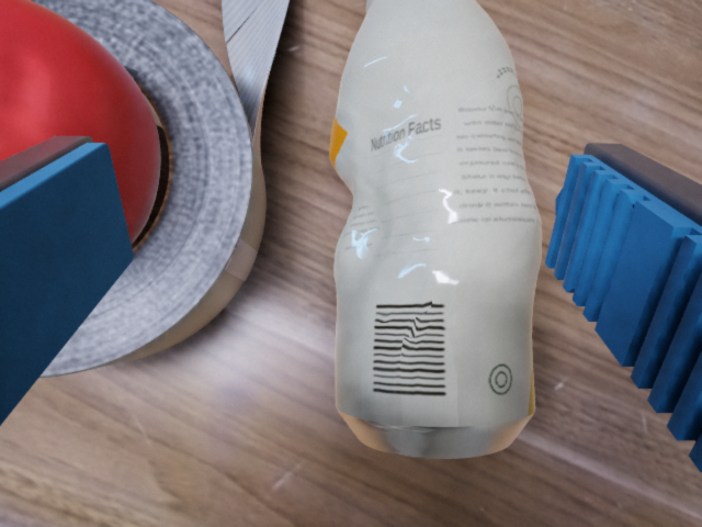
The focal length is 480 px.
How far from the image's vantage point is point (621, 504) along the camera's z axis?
20.4cm

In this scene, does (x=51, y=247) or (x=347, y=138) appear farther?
(x=347, y=138)

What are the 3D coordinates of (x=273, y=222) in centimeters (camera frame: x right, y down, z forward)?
(-3.3, -1.7, 20.5)

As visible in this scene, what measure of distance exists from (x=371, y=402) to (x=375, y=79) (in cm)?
10.0

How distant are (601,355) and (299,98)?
0.567 ft

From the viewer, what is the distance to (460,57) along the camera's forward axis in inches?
5.73

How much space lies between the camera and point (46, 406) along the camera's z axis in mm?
189

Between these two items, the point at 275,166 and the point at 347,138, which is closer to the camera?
the point at 347,138

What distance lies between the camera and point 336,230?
0.678 feet

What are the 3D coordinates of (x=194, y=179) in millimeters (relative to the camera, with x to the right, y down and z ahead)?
(-50, -27, 155)

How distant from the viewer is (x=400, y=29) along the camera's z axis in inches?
5.96

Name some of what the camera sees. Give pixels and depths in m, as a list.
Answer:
- bottle (456,171): 0.137 m

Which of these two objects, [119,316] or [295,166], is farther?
[295,166]

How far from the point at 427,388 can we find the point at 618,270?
0.079 metres

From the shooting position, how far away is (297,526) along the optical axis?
0.192 m

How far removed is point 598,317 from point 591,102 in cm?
18.8

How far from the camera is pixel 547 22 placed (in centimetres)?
22.6

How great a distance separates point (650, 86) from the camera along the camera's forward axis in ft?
0.745
